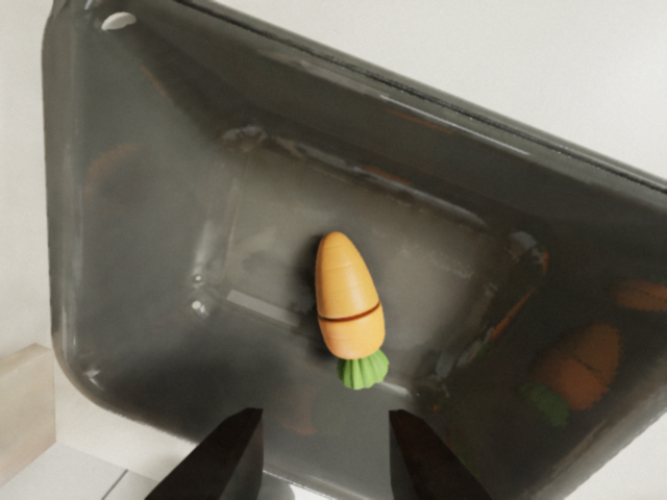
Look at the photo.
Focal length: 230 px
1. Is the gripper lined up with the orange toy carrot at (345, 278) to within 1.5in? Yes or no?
no
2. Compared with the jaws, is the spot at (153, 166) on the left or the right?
My answer: left.
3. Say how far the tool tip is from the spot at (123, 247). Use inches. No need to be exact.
Looks like 5in.
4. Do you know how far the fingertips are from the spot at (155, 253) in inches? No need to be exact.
It's 5in.
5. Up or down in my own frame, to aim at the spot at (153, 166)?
Looks like up.
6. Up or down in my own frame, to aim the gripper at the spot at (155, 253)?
Shift up.
